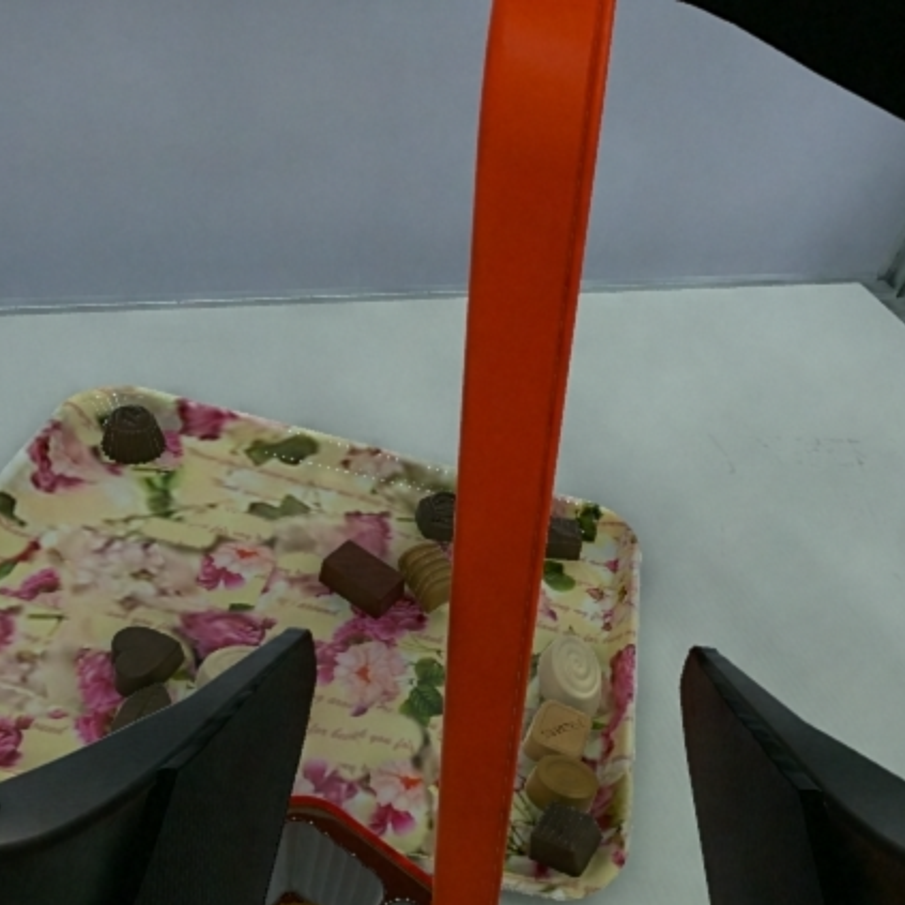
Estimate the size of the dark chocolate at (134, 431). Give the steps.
True span ≈ 2.9 cm
Opposite edges: (131, 464), (138, 404)
Span in pixels = √((138 − 131)² + (464 − 404)²) = 60 px
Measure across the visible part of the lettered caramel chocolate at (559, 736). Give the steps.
True span ≈ 2.5 cm
Opposite edges: (530, 725), (586, 747)
Span in pixels = √((586 − 530)² + (747 − 725)²) = 60 px
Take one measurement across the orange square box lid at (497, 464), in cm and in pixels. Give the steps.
True span ≈ 1.3 cm
Opposite edges: (458, 459), (555, 472)
Span in pixels = √((555 − 458)² + (472 − 459)²) = 98 px
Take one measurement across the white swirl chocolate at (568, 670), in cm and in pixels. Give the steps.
True span ≈ 3.1 cm
Opposite edges: (539, 660), (600, 682)
Span in pixels = √((600 − 539)² + (682 − 660)²) = 65 px
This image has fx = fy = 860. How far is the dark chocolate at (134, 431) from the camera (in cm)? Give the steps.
Depth = focal length × true span ÷ span in pixels = 860 × 2.9 ÷ 60 = 41.6 cm
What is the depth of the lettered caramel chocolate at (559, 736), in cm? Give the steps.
Depth = focal length × true span ÷ span in pixels = 860 × 2.5 ÷ 60 = 35.8 cm
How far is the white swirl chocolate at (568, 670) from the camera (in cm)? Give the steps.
Depth = focal length × true span ÷ span in pixels = 860 × 3.1 ÷ 65 = 41.0 cm
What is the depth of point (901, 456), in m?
0.615
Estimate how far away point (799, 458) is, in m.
0.581
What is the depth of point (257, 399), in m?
0.489
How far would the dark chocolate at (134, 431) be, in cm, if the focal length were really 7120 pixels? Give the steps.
Depth = focal length × true span ÷ span in pixels = 7120 × 2.9 ÷ 60 = 344.1 cm
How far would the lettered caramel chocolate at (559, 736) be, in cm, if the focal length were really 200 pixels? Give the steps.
Depth = focal length × true span ÷ span in pixels = 200 × 2.5 ÷ 60 = 8.3 cm
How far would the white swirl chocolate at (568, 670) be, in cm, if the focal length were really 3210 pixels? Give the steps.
Depth = focal length × true span ÷ span in pixels = 3210 × 3.1 ÷ 65 = 153.1 cm
